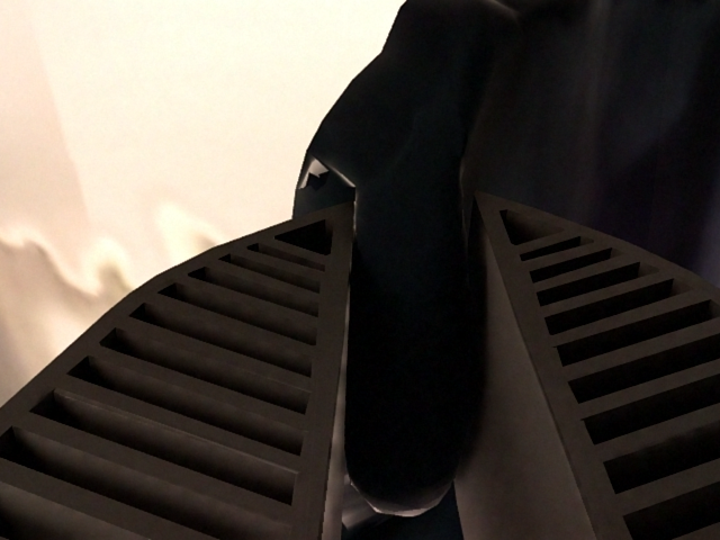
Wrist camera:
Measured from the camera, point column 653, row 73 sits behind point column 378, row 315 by 5.7 centimetres.
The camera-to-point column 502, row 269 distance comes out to 6.3 centimetres.
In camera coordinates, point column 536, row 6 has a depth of 8.5 centimetres.
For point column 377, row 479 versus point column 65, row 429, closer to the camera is point column 65, row 429.
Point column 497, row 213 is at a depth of 7.0 centimetres.
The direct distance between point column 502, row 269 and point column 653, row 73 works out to 7.2 centimetres.
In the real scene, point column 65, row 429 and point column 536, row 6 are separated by 5.8 centimetres, point to point.
